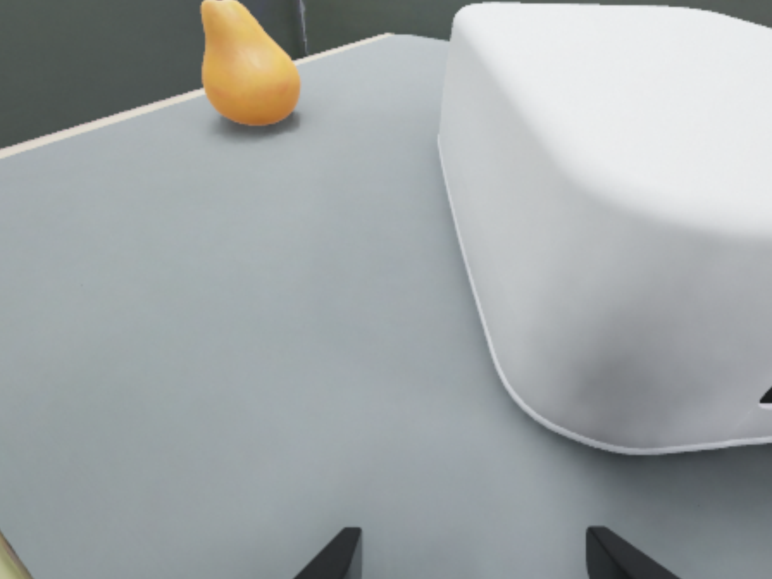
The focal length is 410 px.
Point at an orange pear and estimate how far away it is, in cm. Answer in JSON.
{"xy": [236, 52], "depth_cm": 29.5}
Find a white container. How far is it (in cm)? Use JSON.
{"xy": [740, 154], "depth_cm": 10.7}
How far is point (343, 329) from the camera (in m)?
0.172
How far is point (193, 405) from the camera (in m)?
0.144
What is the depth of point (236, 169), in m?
0.280
